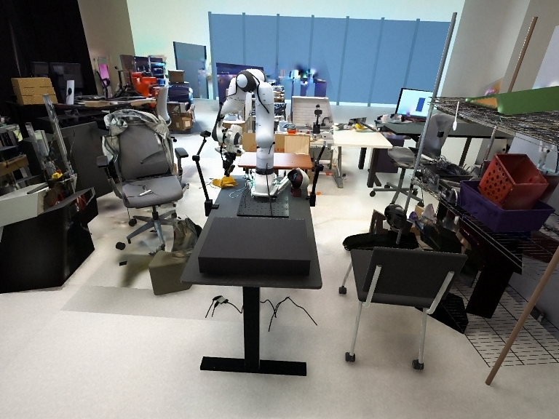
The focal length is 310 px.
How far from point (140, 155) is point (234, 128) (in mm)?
1083

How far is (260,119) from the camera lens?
179.4cm

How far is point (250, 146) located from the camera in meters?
2.758

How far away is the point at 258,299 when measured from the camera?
4.737 feet

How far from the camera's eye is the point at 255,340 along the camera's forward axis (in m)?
1.567

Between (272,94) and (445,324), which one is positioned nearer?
(272,94)

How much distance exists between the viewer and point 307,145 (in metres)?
2.742

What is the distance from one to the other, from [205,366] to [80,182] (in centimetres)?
253.5

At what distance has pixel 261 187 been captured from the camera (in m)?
1.916

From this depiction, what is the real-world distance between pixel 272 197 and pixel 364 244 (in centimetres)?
110.8

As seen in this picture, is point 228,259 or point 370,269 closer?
point 228,259

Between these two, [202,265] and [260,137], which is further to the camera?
[260,137]

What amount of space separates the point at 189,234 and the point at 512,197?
1.944 metres

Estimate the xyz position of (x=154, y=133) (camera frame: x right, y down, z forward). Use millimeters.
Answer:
(-1077, -656, 2674)

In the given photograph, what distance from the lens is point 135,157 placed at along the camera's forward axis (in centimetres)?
261.7

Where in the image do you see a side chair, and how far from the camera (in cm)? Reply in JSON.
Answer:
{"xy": [399, 273], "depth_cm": 141.4}

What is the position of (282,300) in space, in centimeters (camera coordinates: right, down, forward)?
(2.3, 63.8, 216.4)

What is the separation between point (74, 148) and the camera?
3141 mm
